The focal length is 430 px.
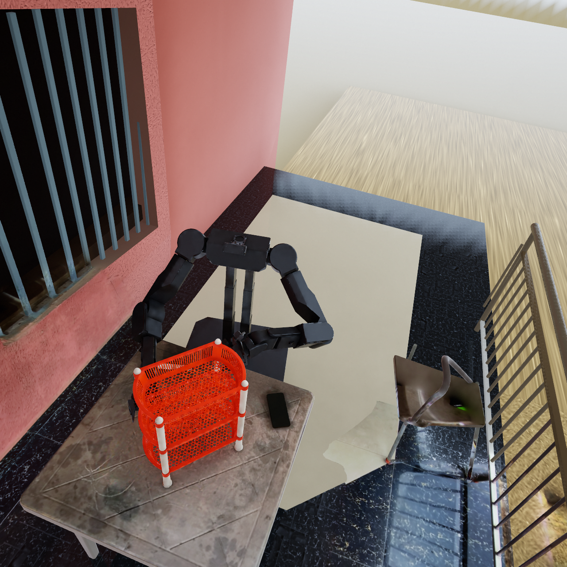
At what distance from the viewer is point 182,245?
5.979 ft

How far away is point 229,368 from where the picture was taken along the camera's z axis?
150.3 centimetres

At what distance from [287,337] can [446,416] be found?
1.047 meters

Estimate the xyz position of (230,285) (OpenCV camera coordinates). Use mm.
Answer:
(-264, 10, 2113)

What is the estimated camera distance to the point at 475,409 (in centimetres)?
222.1

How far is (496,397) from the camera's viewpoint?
8.252 feet

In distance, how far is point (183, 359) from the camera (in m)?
1.458

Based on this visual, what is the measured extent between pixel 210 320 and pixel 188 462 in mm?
1316

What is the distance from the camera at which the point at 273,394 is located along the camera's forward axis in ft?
6.042

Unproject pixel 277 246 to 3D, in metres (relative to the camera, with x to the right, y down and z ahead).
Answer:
(-0.027, -0.156, 1.822)

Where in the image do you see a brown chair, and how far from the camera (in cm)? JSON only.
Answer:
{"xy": [456, 396], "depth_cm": 226.9}

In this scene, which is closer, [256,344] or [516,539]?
[256,344]

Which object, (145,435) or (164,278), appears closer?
(145,435)

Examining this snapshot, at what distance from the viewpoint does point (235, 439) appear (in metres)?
1.577

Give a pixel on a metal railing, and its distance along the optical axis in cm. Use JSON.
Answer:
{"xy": [561, 332], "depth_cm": 197.7}

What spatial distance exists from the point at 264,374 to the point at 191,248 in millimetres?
974

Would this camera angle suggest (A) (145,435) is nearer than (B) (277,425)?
Yes

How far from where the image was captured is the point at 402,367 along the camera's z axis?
2375 mm

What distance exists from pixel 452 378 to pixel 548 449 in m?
0.616

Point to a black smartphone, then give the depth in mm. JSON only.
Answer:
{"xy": [283, 417], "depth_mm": 1762}
